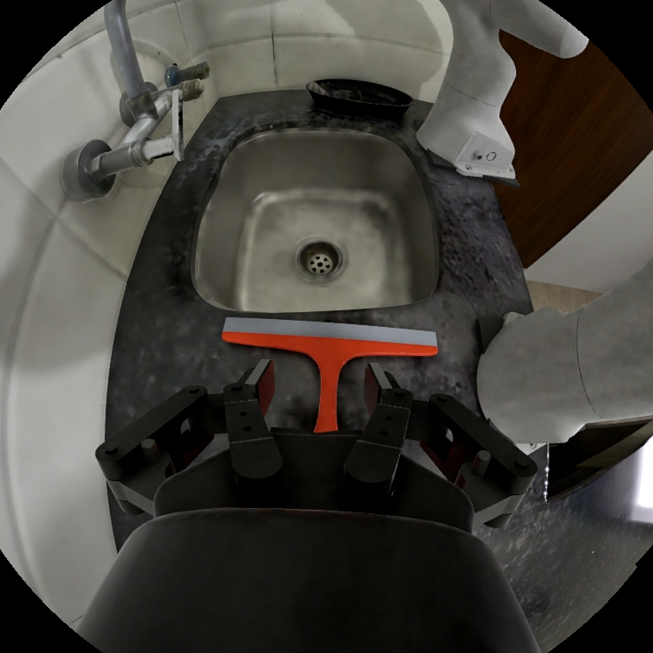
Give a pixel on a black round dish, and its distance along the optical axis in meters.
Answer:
(389, 101), 0.477 meters

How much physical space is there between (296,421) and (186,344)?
0.155 meters

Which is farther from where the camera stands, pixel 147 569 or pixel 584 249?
pixel 584 249

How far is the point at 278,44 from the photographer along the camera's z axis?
36.4 centimetres

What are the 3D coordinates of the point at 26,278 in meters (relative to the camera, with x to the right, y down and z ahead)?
(-0.283, -0.047, 0.138)

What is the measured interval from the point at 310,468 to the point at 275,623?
0.056 metres

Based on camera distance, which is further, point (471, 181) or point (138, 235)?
point (471, 181)

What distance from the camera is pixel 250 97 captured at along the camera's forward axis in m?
0.476

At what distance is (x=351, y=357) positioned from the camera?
0.903 feet

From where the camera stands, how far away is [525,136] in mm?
526

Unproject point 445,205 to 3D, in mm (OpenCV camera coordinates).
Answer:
(187, -192, 370)

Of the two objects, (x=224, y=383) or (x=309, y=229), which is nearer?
(x=224, y=383)

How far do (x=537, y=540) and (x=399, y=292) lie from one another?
1.705ft

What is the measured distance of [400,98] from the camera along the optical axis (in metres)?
0.459

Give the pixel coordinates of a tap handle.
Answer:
[149,151]

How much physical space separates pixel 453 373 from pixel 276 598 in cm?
31.5

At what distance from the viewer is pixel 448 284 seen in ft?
1.064

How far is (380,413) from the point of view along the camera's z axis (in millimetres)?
85

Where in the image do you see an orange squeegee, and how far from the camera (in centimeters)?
[359, 341], 28.4 centimeters

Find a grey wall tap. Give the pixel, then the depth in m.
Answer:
(78, 183), 0.164 m

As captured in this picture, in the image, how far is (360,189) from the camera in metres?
0.606
